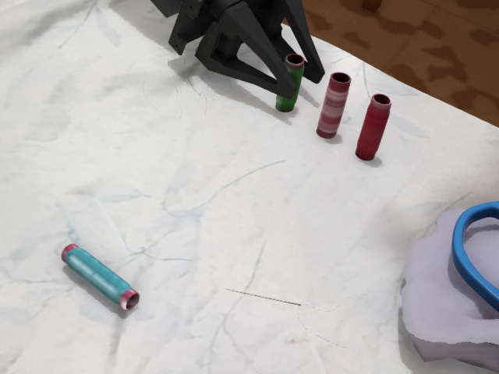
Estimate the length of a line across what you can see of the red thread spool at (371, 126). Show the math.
Physical size ≈ 1.6 cm
Opposite edges: (363, 124), (384, 130)
Size in the image = √((384 − 363)² + (130 − 124)²) = 22 px
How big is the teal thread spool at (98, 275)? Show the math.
Physical size ≈ 5.9 cm
Opposite edges: (64, 248), (136, 305)
Size in the image = √((136 − 64)² + (305 − 248)²) = 92 px
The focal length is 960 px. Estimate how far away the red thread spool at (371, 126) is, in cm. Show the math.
Distance from the camera = focal length × physical size ÷ size in the image = 960 × 1.6 ÷ 22 = 69.8 cm
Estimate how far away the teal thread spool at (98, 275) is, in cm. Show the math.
Distance from the camera = focal length × physical size ÷ size in the image = 960 × 5.9 ÷ 92 = 61.6 cm
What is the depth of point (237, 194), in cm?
69.3
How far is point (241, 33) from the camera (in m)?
0.720
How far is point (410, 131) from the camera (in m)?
0.767
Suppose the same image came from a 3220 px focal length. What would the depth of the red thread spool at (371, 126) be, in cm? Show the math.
Distance from the camera = focal length × physical size ÷ size in the image = 3220 × 1.6 ÷ 22 = 234.2 cm
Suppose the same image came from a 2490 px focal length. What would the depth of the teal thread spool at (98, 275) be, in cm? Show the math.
Distance from the camera = focal length × physical size ÷ size in the image = 2490 × 5.9 ÷ 92 = 159.7 cm
